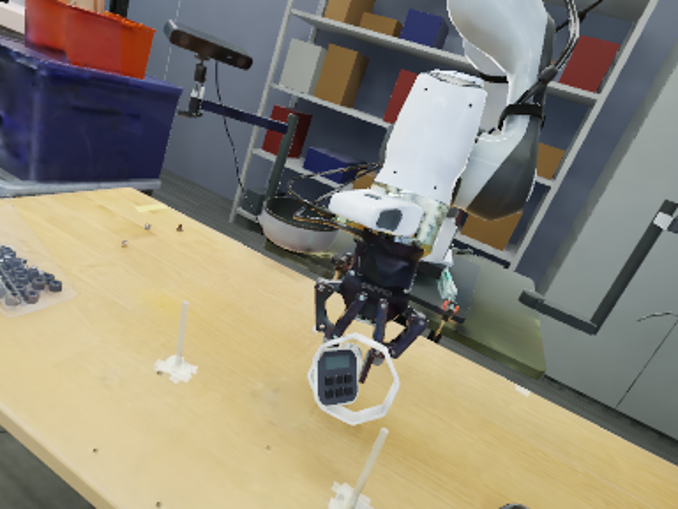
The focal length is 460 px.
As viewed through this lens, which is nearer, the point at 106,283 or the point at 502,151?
the point at 502,151

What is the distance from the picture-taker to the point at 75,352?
1.670 ft

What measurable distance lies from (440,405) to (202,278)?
43.5 cm

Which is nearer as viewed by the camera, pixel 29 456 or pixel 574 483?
pixel 574 483

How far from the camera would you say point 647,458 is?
0.756 metres

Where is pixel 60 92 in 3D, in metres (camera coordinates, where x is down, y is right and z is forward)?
(-0.517, -0.890, 1.388)

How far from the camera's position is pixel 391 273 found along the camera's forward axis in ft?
1.653

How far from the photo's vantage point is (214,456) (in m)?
0.452

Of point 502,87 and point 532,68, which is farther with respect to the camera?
point 502,87

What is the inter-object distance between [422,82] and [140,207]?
2.363 ft

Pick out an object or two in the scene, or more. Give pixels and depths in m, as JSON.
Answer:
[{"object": "white vr controller", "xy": [332, 384], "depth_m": 0.500}]

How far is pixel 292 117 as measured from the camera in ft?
3.778

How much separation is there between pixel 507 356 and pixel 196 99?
2.468ft

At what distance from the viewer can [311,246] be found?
0.943 m

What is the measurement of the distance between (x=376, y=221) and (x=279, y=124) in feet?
2.556

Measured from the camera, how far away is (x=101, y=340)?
1.787ft

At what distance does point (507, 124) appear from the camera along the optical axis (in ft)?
1.907

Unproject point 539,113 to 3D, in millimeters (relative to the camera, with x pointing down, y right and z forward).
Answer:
(-163, 230, 556)
